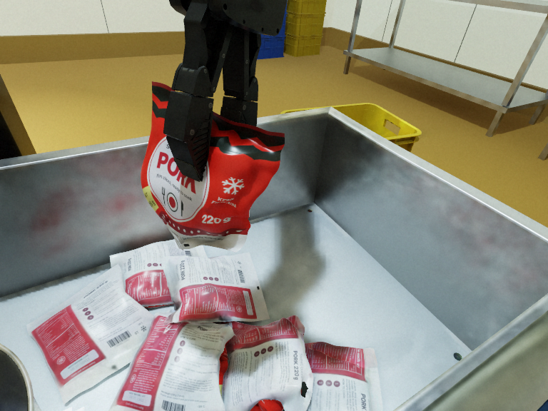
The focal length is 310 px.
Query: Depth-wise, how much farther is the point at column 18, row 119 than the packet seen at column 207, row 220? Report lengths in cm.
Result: 45.7 centimeters
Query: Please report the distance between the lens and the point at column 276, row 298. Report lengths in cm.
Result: 55.2 centimeters
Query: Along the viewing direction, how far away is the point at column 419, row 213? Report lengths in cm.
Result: 50.2 centimeters
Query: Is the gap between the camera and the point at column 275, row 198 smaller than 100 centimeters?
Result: yes
